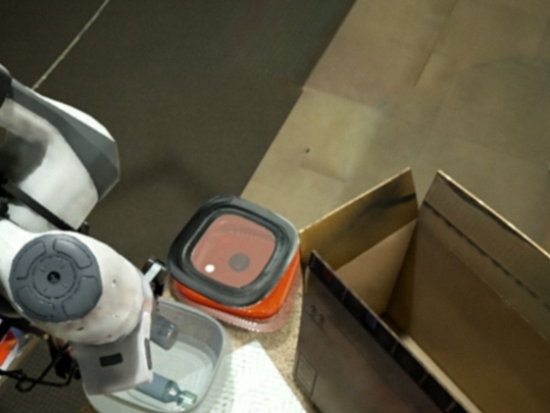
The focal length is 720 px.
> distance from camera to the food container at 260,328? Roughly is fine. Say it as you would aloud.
One hundred centimetres
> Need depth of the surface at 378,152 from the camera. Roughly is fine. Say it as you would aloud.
Two hundred forty-one centimetres
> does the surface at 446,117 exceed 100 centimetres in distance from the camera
Yes
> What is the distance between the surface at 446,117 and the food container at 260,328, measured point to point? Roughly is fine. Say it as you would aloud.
One hundred seventy centimetres
